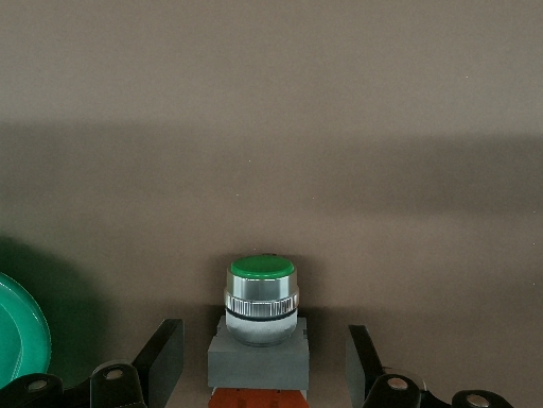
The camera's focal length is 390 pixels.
Seen from the camera, the surface at 386,18 lies at a depth of 15 cm.
Taking depth into account, the surface at 386,18 and the surface at 462,142 are 6 cm apart.
By my estimate, the surface at 270,24 is 15 cm from the camera.
The estimated depth of the surface at 351,155 from the camera is 16 cm.
Seen from the camera, the surface at 432,111 lies at a depth of 15 cm.
The surface at 462,142 is at a depth of 15 cm.
A string stretched from the surface at 351,155 to the surface at 432,111 would measure 4 cm.
The distance between the lens and the surface at 3,66 is 16 cm.
